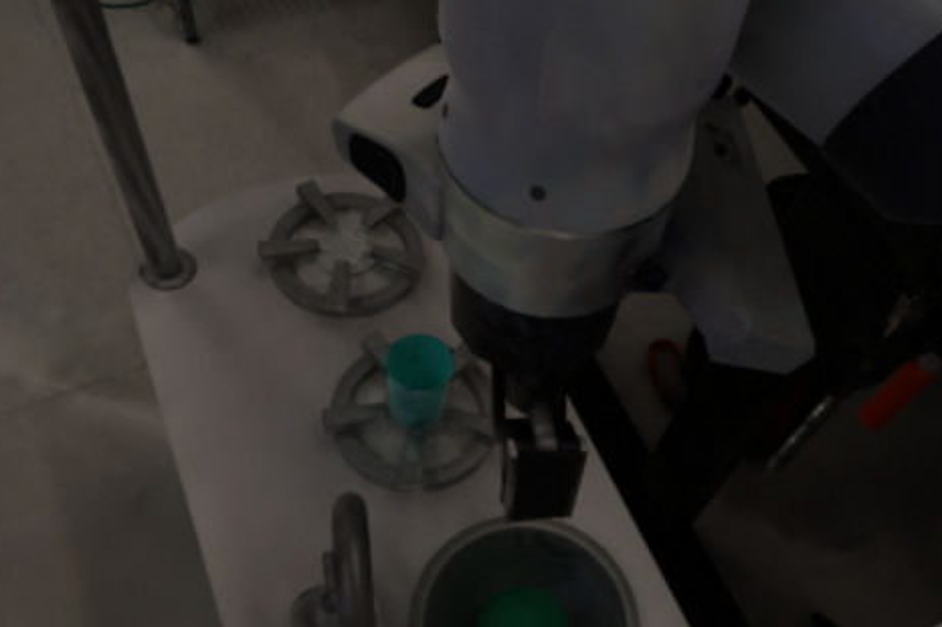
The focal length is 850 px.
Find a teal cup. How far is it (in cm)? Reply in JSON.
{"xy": [415, 363], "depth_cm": 64.4}
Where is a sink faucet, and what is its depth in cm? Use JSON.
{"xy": [354, 534], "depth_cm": 44.6}
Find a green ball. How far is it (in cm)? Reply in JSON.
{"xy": [526, 625], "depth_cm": 60.4}
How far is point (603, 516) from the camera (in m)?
0.66
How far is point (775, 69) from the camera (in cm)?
26.4
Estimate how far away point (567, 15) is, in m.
0.21
